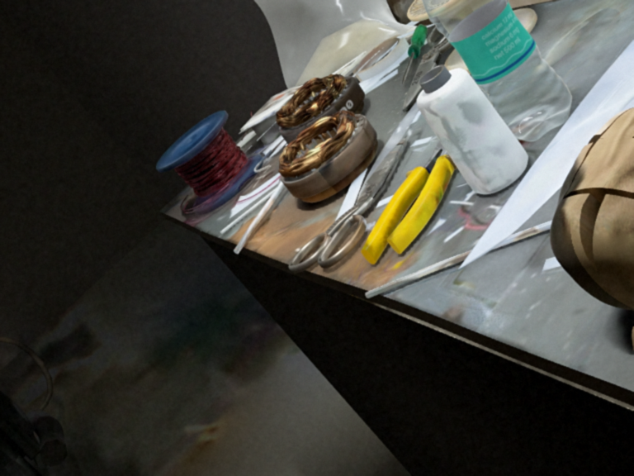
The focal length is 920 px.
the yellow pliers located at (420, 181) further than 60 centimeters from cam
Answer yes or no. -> yes
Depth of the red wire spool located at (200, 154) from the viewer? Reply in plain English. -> In camera coordinates, the red wire spool located at (200, 154) has a depth of 140.3 centimeters.
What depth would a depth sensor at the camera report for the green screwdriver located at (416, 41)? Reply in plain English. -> The z-distance from the camera to the green screwdriver located at (416, 41) is 137.1 centimeters.
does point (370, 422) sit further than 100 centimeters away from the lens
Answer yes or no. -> yes
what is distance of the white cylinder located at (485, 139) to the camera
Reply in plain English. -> The image puts the white cylinder located at (485, 139) at a depth of 84.6 centimeters.
